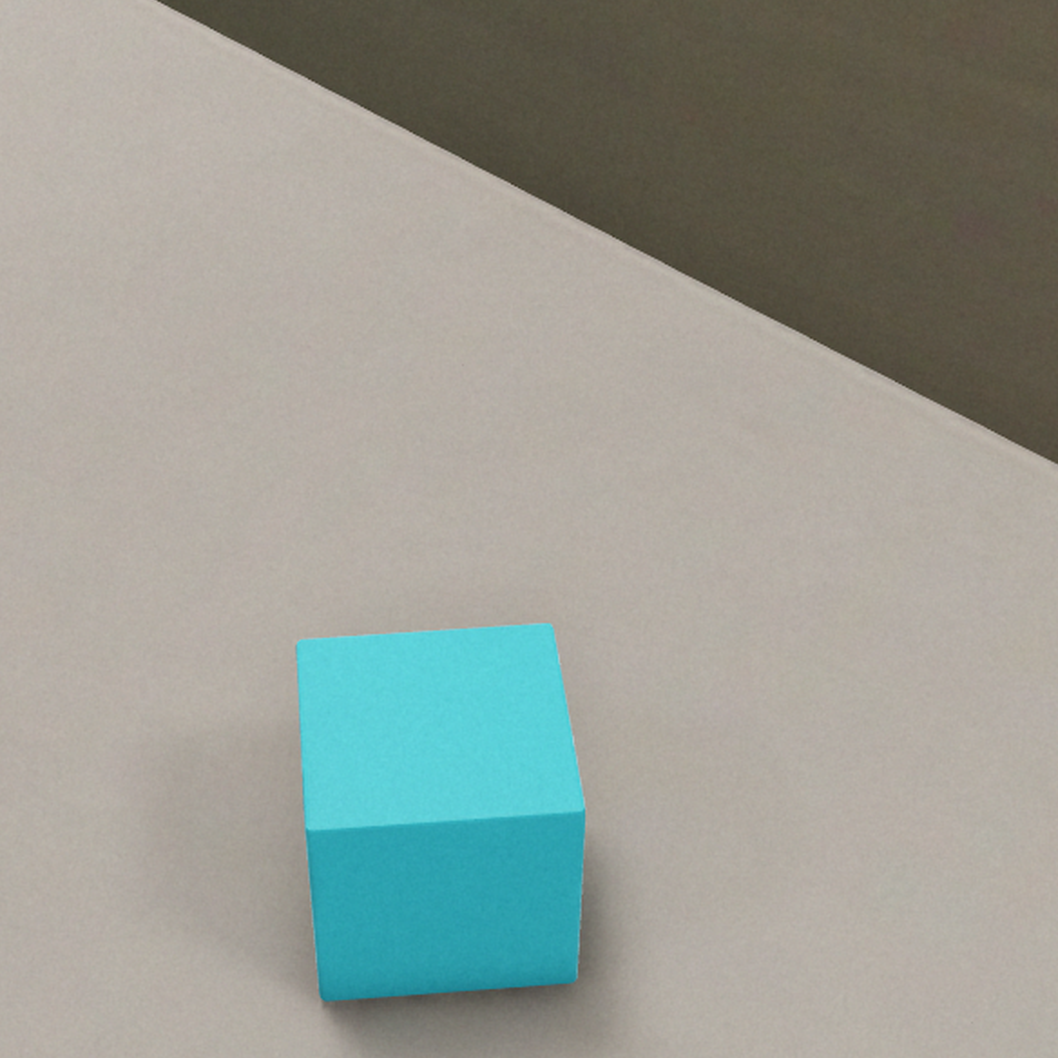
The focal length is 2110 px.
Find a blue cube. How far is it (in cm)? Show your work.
Position in the image: (415, 794)
Edges: (432, 630), (456, 992)
Span in the image = sqrt((456 - 432)**2 + (992 - 630)**2) = 363 px
Actual span ~ 5.5 cm
Depth = focal length * actual span / span in the image = 2110 * 5.5 / 363 = 32.0 cm
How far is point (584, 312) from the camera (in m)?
0.454
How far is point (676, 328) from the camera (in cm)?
44.9
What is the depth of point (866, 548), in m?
0.398
